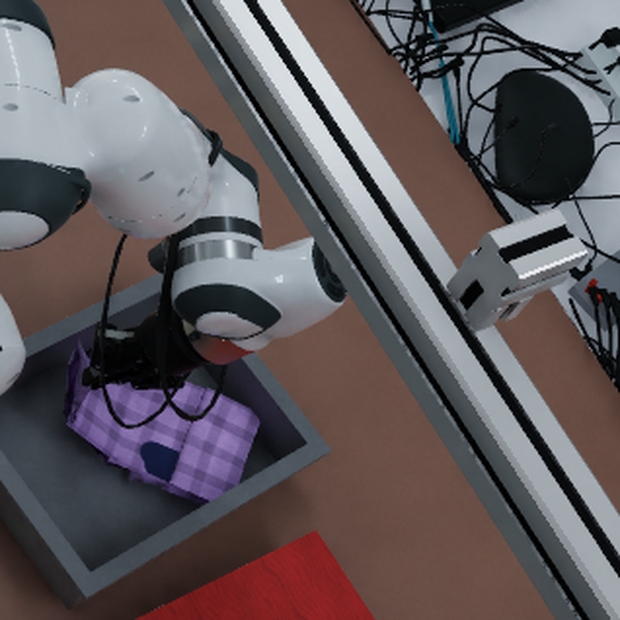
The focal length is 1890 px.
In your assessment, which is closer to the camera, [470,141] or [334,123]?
[334,123]

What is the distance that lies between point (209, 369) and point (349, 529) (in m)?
0.26

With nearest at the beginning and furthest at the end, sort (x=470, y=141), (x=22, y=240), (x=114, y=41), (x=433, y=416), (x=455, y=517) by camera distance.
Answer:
(x=433, y=416)
(x=22, y=240)
(x=455, y=517)
(x=114, y=41)
(x=470, y=141)

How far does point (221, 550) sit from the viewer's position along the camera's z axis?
7.210ft

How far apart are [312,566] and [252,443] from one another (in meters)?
0.21

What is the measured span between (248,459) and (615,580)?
1.40 metres

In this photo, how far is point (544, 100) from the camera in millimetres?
2787

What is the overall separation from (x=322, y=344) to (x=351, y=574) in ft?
1.06

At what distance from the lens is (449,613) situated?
2273mm

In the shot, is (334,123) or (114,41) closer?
(334,123)

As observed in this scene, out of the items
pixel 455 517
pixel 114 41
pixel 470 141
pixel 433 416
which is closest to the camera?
pixel 433 416

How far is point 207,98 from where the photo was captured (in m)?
2.57

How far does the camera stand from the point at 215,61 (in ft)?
3.32

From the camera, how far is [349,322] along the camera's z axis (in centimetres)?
245.7

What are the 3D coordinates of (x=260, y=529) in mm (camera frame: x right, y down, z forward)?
(-59, 261, 2234)

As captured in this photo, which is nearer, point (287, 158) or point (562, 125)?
point (287, 158)

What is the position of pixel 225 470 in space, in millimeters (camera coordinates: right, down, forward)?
(-100, 190, 2222)

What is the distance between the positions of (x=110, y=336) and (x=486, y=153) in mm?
891

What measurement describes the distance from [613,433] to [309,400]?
1.454 ft

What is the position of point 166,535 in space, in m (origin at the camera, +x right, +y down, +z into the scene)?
(-0.159, 0.250, 2.088)

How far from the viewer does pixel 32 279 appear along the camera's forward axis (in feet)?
7.55

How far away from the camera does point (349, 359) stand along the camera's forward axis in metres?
2.42

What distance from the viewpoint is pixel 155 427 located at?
2223 mm
